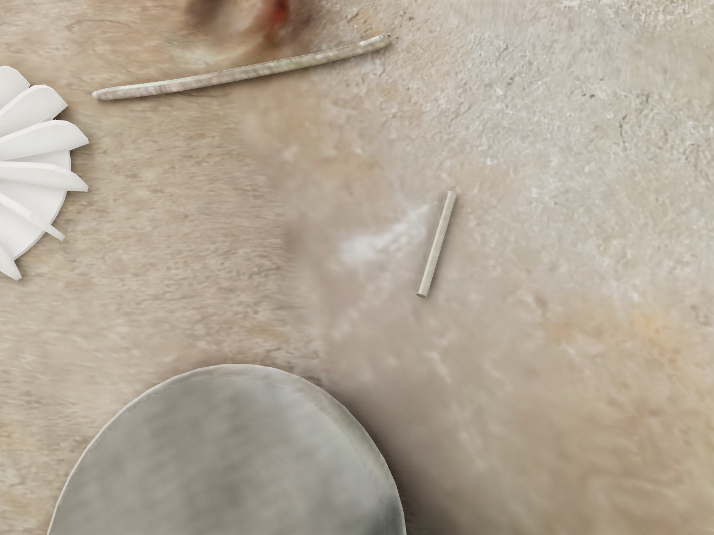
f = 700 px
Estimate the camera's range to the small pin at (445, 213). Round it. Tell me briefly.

The small pin at (445, 213) has a depth from the camera of 27 cm.

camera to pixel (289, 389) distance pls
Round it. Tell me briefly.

Looking through the camera, pixel (289, 389) is about 22 cm away.

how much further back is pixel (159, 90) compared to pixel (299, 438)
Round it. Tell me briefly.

Pixel (159, 90) is farther from the camera than pixel (299, 438) by 9 cm.

